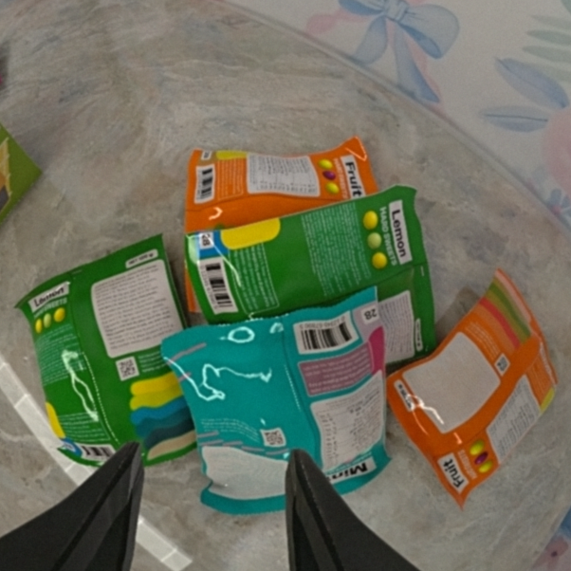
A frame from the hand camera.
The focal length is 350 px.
Camera-to-spot at pixel (119, 407) range? Reply in plain English.
Roughly 0.198 m from the viewpoint.

What is the direct line distance between the orange snack bag at (482, 373) and the teal blue snack bag at (270, 380)? Reply in plain English.
Looks like 0.156 m.

Is the teal blue snack bag at (270, 380) or is the orange snack bag at (482, 373) the farther one from the camera? Reply in plain English.
The more distant is the orange snack bag.

What's the depth of the spot at pixel (480, 339) in this frame? Reply in plain English.
About 0.232 m.

I need to know: is the spot at pixel (245, 482) over 0.41 m from the camera? True or false?
false

How far off is the spot at pixel (441, 307) from whoever took this picture? Reply in plain English.
The depth is 0.277 m.

Farther one, the spot at pixel (556, 363) or the spot at pixel (457, 446)? Reply in plain English.
The spot at pixel (556, 363), I'd say.

please estimate depth for the spot at pixel (0, 242)
Reply in plain English.
The spot at pixel (0, 242) sits about 0.247 m away.

